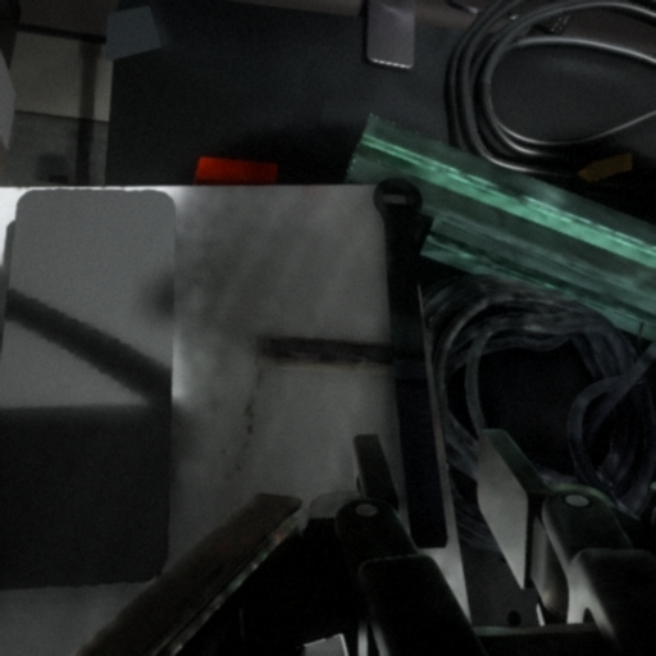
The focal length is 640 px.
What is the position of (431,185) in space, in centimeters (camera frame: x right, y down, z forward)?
(4.6, -6.4, 28.7)

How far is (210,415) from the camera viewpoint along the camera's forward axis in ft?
0.746

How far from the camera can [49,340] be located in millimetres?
199

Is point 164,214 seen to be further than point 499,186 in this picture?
No

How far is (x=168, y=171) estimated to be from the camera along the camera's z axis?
0.319 meters

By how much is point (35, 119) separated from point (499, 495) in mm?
1390

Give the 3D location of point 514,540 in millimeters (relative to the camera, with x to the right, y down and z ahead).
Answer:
(40, 46, 138)

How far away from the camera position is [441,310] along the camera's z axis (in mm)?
290

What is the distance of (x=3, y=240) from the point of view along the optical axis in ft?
0.775

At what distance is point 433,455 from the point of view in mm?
223

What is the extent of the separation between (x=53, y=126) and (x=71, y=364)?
1274 millimetres

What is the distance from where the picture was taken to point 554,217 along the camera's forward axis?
305mm

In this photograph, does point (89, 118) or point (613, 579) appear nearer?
point (613, 579)

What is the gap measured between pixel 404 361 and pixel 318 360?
0.032m

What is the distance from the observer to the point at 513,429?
0.984ft

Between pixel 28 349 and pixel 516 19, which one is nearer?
pixel 28 349

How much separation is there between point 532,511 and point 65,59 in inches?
58.76

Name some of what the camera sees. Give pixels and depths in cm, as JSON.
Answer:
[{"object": "long black strip", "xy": [413, 365], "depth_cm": 23.9}, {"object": "grey cable coil", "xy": [639, 451], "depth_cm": 29.5}, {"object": "grey block", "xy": [60, 468], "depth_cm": 18.8}]
